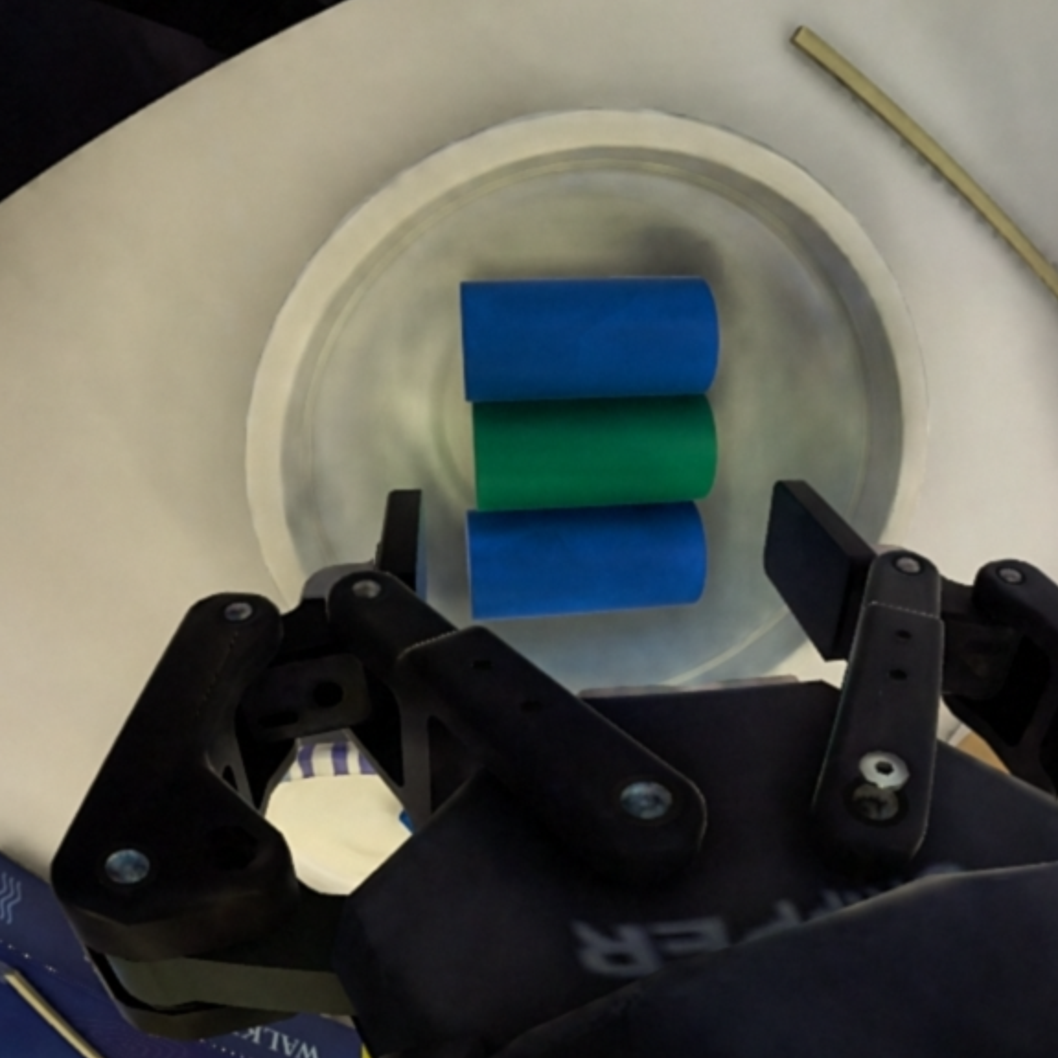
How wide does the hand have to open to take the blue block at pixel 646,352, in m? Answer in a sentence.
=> The blue block at pixel 646,352 is roughly 0.028 m across.
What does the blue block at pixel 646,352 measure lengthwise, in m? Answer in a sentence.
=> The maximum extent of the blue block at pixel 646,352 is roughly 0.060 m.
